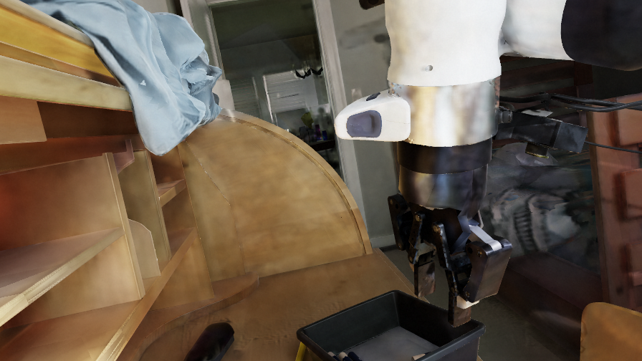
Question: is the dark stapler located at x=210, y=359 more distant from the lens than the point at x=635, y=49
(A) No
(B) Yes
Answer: (B) Yes

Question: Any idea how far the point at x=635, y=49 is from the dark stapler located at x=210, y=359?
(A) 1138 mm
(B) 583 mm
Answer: (B) 583 mm

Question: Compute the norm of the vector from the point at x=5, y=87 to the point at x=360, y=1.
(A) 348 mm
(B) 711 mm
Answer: (B) 711 mm

